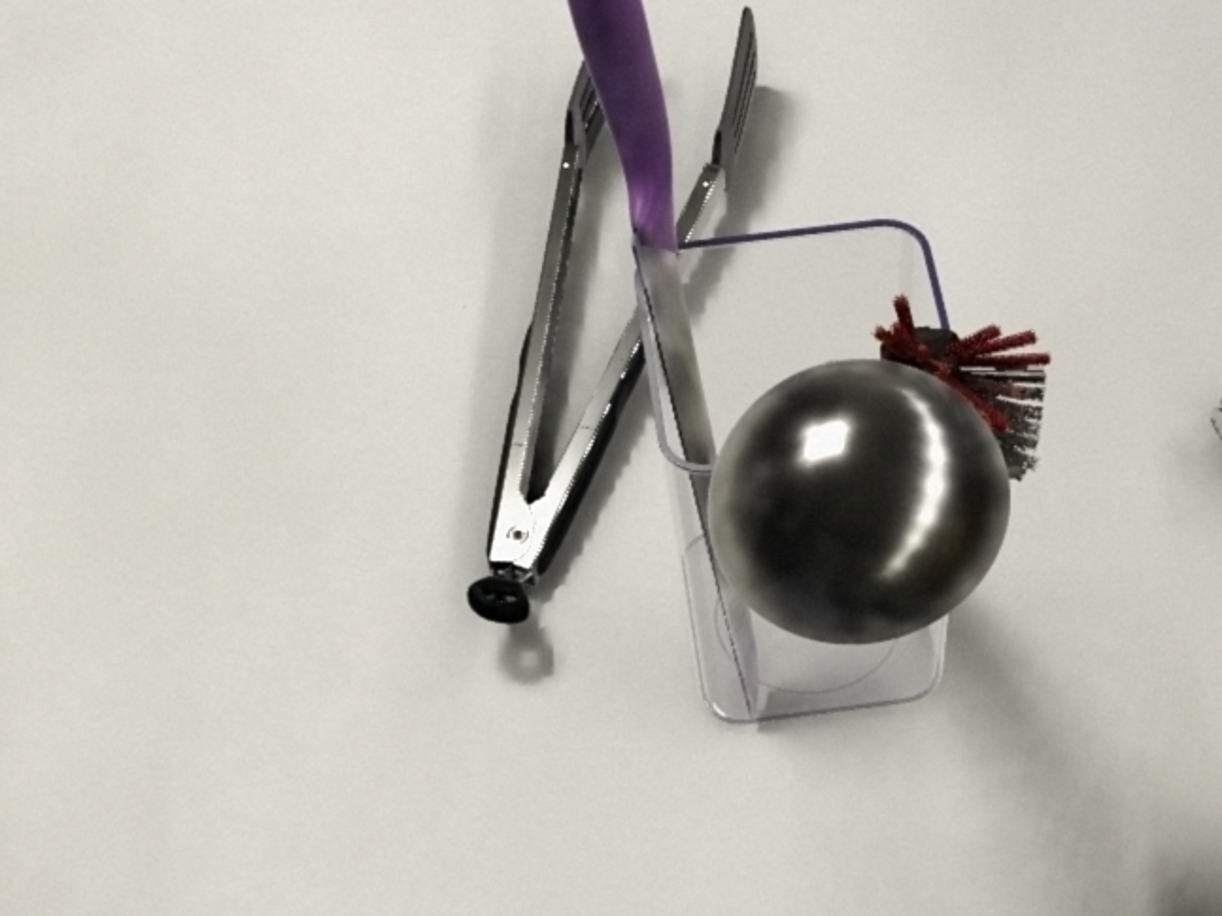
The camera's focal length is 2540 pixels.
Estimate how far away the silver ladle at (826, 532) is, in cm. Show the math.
Physical span ≈ 8.6 cm
Opposite edges: (751, 608), (963, 397)
Apparent span = √((963 − 751)² + (608 − 397)²) = 299 px
Depth = focal length × physical span ÷ apparent span = 2540 × 8.6 ÷ 299 = 73.1 cm
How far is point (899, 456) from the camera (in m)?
0.710
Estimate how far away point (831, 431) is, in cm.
71.4
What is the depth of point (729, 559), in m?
0.730
